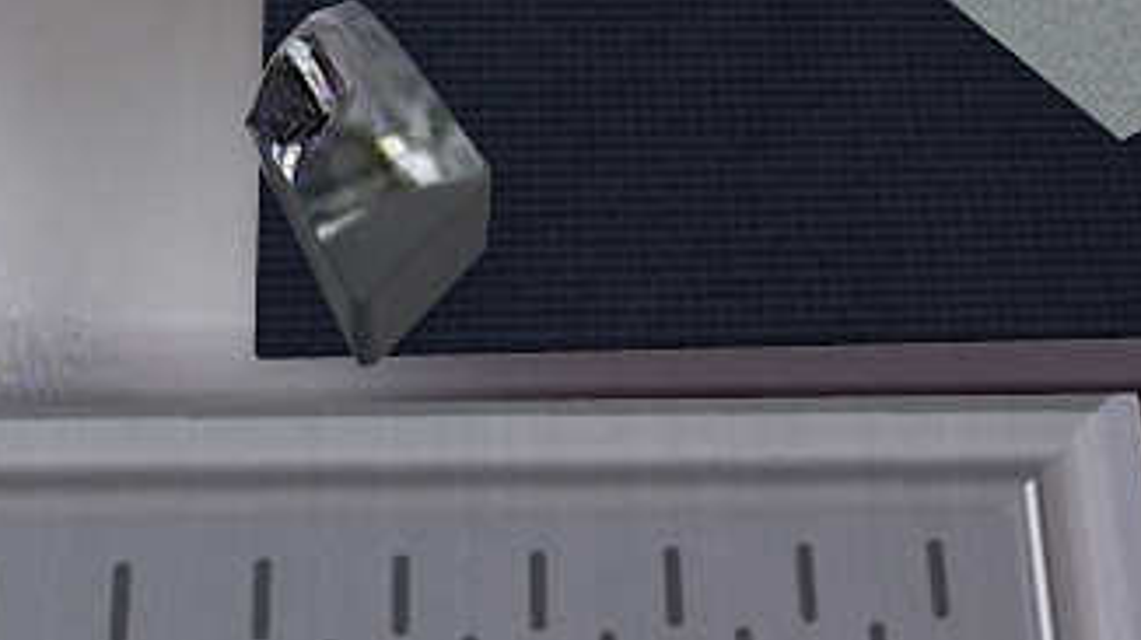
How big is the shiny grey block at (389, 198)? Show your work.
Physical size ≈ 14.1 cm
Edges: (303, 21), (438, 296)
Size in pixels = sqrt((438 - 303)^2 + (296 - 21)^2) = 306 px
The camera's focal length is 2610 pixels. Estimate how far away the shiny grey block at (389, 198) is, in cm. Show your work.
Depth = focal length * physical size / size in pixels = 2610 * 14.1 / 306 = 120.3 cm
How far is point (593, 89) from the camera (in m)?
1.218
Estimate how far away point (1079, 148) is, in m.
1.232
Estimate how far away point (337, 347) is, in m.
1.135
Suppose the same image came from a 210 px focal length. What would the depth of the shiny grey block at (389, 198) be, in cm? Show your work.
Depth = focal length * physical size / size in pixels = 210 * 14.1 / 306 = 9.7 cm
